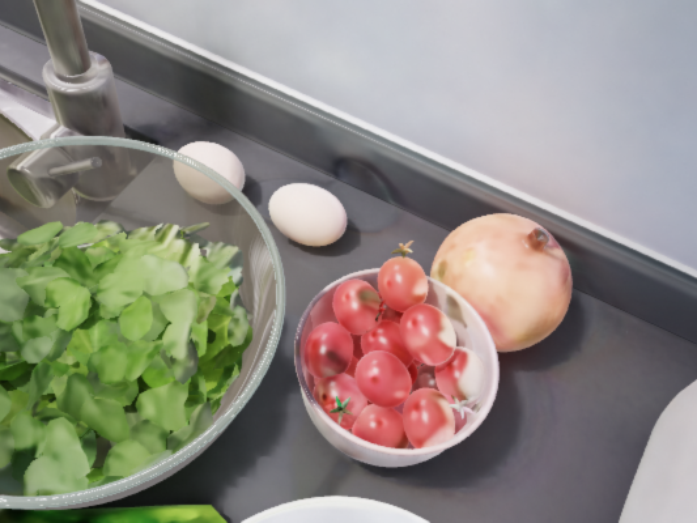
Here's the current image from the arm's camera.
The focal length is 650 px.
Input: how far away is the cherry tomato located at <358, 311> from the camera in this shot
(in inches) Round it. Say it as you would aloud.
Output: Fourteen inches.
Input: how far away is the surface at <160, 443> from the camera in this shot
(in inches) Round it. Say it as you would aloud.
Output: Twelve inches.
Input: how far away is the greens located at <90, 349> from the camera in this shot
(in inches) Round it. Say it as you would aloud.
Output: Thirteen inches.
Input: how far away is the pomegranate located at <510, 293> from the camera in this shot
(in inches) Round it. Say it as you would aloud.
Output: Fifteen inches.
